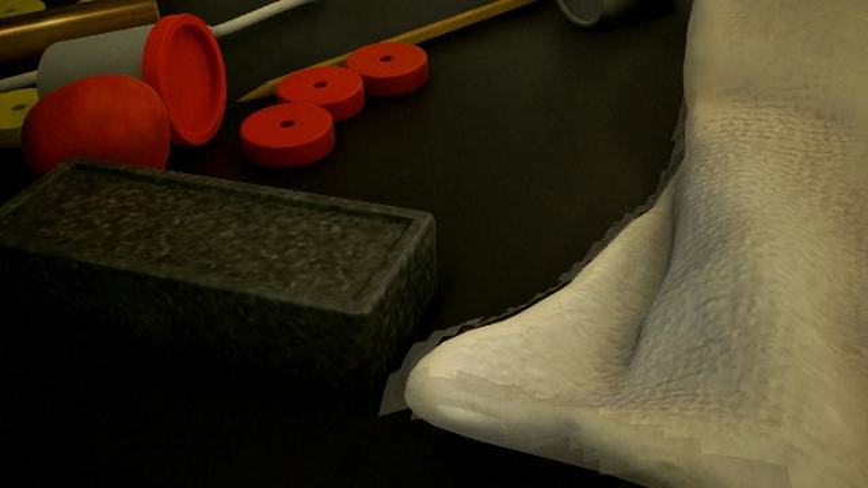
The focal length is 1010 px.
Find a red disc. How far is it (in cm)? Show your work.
Position in the image: (273, 138)
Opposite edges: (241, 135), (334, 135)
Span in pixels = 334 - 241 = 93 px
Actual span ≈ 3.4 cm
Depth = focal length × actual span / span in pixels = 1010 × 3.4 / 93 = 36.9 cm
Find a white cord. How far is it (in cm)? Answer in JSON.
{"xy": [277, 8], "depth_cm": 48.5}
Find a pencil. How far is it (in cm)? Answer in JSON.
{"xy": [492, 12], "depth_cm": 47.6}
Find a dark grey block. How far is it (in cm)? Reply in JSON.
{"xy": [278, 258], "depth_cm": 27.0}
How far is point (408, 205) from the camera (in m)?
0.34
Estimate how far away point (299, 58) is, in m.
0.45
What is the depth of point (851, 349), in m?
0.22
